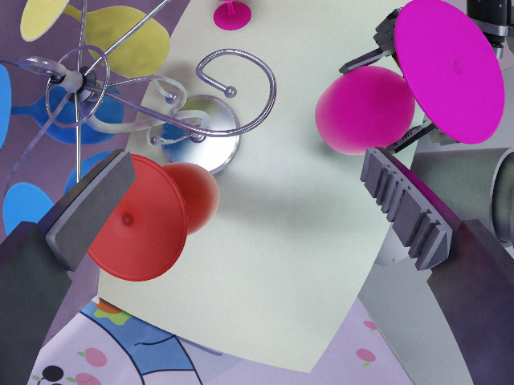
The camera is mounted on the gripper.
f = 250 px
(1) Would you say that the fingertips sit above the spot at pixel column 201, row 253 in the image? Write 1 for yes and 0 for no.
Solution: 1.
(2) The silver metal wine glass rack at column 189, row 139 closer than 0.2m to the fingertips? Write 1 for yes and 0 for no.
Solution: 0
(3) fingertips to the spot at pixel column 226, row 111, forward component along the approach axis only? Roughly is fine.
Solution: About 14in.
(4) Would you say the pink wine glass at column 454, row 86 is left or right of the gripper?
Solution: Right.
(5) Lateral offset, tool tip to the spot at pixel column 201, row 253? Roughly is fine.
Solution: Left: 4in.
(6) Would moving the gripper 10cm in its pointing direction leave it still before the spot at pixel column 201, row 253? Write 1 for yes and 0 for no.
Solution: 1
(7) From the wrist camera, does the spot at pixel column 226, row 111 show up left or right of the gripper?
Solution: Left.
